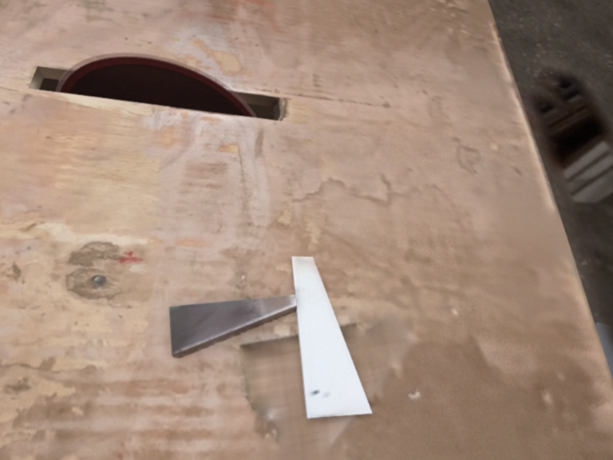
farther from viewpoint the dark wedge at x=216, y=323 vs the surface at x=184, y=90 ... the surface at x=184, y=90
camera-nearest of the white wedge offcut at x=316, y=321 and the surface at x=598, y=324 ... the white wedge offcut at x=316, y=321
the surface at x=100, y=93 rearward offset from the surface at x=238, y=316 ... 12.8 centimeters
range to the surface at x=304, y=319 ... 37.8 centimeters
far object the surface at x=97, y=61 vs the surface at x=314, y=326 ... the surface at x=97, y=61
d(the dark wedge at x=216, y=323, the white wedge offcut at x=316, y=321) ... 9.7 centimeters
